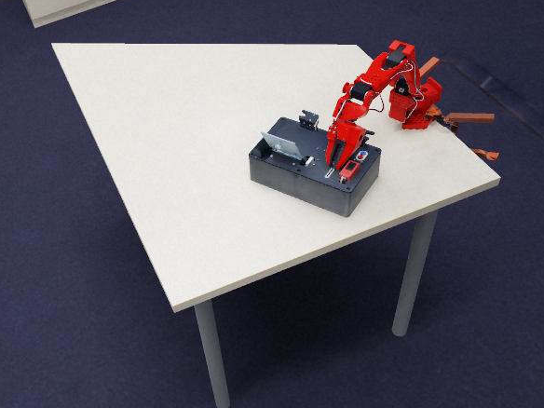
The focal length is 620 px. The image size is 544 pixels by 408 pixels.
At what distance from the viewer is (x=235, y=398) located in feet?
6.246

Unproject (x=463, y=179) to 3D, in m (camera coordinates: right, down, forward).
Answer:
(0.413, -0.051, 1.492)

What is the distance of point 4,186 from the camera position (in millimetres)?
2571

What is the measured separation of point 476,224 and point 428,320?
1.480 ft

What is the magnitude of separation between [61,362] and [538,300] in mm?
1555

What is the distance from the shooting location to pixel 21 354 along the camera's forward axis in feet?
6.593

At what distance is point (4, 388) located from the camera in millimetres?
1921

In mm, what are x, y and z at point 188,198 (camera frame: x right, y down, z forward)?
(-203, -11, 1480)

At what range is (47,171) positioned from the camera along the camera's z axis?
262.3 cm

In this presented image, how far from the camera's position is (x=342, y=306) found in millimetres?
2127

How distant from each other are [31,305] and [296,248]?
4.069 ft

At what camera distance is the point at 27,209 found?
2.475 metres

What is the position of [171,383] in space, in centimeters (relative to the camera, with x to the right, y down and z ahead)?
(-32.2, 57.5, 193.7)

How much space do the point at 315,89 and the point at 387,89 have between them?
0.181 m

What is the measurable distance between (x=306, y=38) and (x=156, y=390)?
6.421 feet

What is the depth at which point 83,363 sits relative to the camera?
6.512 feet

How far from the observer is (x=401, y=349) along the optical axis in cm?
201.7
